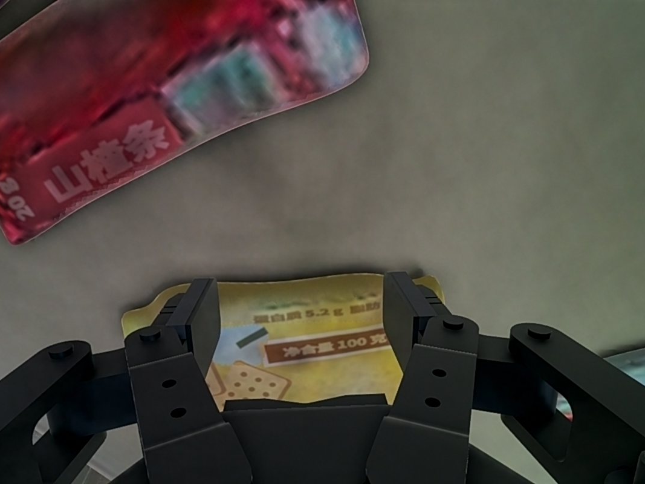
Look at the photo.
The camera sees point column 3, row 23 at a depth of 15.3 centimeters.
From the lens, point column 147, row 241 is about 19.3 centimeters away.
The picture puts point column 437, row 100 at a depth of 17.6 centimeters.
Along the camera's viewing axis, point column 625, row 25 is 16.9 centimeters out.
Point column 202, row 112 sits 15.6 centimeters from the camera.
